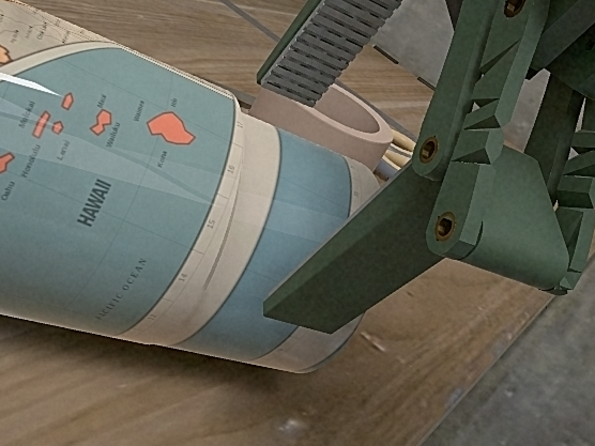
i need the depth for the spot at [489, 336]
Options: 168.6 cm | 19.9 cm | 82.7 cm | 40.5 cm
40.5 cm
Looking at this photo, what's the depth of the spot at [304, 384]?
Options: 14.8 cm | 7.6 cm | 56.9 cm | 29.1 cm
29.1 cm
Guess how far the spot at [173, 224] is from the lens.
Options: 2.5 cm | 21.1 cm | 10.3 cm | 5.0 cm
21.1 cm
